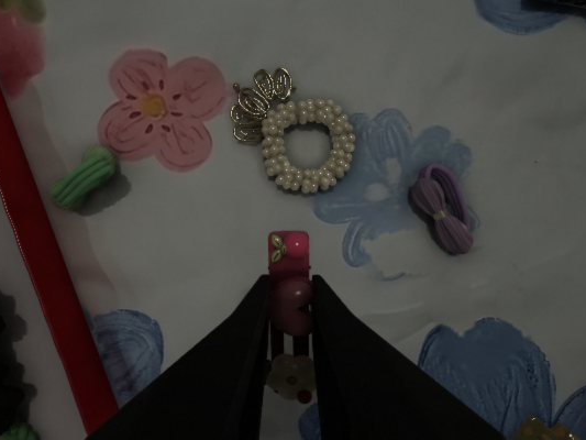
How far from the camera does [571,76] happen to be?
0.661 ft

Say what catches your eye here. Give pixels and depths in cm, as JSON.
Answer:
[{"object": "white pearl hair tie", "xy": [334, 168], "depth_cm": 19.0}, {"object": "pink hair clip", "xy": [296, 310], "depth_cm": 10.7}, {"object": "purple hair accessory", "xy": [454, 228], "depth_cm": 18.7}, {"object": "green hair tie", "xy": [92, 166], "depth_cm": 16.6}]

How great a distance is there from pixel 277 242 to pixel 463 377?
6.88 inches

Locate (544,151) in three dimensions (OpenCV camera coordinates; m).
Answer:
(0.174, -0.048, 0.210)

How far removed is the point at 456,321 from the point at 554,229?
9.3cm

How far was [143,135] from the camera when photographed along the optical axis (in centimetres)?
19.6

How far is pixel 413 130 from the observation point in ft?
0.666

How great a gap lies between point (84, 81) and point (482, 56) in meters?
0.255

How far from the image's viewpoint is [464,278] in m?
0.203

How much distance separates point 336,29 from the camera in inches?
7.70

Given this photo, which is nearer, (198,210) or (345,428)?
(345,428)

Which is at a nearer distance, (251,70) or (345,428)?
(345,428)

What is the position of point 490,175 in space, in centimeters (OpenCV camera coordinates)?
(13.7, -3.1, 21.1)

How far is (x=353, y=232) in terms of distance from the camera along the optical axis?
0.205 metres

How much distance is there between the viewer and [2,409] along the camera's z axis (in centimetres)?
17.9

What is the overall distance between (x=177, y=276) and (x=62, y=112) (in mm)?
128

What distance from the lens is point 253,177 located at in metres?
0.202
